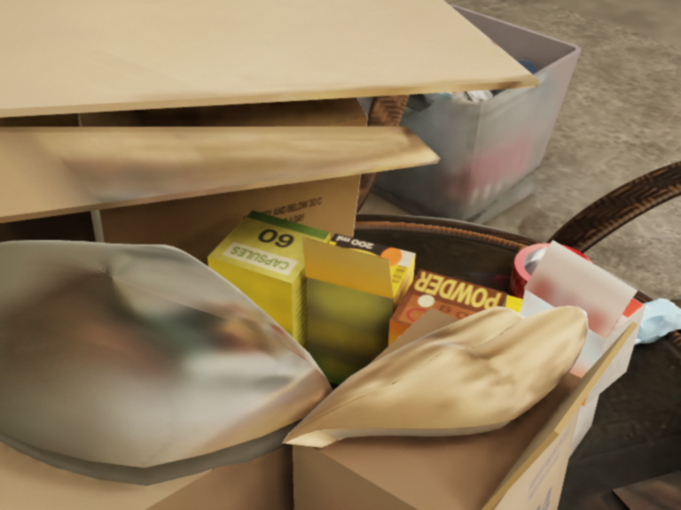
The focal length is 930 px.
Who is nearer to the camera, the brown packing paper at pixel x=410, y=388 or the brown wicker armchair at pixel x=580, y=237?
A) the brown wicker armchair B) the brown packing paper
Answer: B)
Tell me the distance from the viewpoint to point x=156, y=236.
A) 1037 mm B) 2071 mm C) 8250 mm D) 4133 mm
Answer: A)
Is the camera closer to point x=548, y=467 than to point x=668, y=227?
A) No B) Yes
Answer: B)
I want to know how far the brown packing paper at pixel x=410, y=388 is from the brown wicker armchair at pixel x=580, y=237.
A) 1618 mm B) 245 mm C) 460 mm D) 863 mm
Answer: D)
